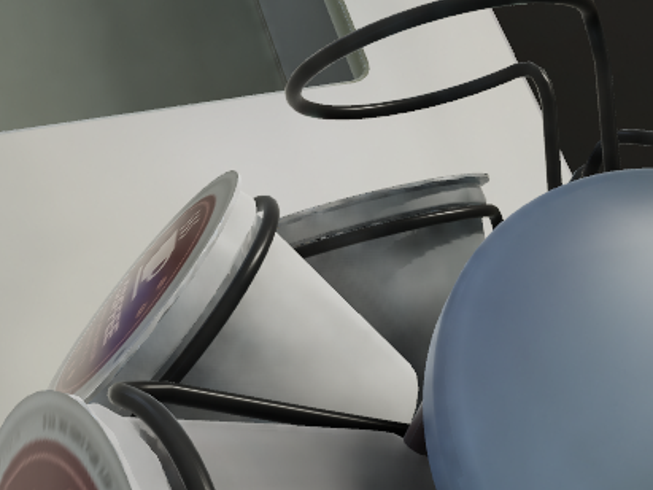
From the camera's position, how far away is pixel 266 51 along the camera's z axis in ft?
2.642

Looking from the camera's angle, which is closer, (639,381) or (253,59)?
(639,381)

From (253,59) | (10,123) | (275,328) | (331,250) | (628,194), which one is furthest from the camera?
(253,59)

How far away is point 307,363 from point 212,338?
0.018 meters

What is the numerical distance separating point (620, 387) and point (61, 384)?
9.3 cm

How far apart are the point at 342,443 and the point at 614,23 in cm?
184.7

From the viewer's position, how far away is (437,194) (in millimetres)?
203

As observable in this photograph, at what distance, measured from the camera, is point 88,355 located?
0.554 feet

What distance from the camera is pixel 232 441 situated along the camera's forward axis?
0.391 ft

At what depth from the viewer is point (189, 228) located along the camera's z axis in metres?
0.171

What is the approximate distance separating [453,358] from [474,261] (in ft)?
0.044

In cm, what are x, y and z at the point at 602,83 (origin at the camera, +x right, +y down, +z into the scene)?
(4.2, -2.4, 16.7)

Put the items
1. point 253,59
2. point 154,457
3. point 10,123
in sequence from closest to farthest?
1. point 154,457
2. point 10,123
3. point 253,59

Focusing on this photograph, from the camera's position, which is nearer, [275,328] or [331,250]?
[275,328]

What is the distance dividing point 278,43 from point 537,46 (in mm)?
1100

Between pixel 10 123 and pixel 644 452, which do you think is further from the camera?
pixel 10 123

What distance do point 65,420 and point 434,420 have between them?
38 millimetres

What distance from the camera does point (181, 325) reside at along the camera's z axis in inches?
6.03

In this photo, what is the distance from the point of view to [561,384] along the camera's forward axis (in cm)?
11.7

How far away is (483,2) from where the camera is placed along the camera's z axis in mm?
148

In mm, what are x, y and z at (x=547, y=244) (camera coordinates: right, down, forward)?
(25, 0, 127)

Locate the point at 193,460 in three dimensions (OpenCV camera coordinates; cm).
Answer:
(-1.3, 2.1, 10.6)

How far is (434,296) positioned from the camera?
202mm
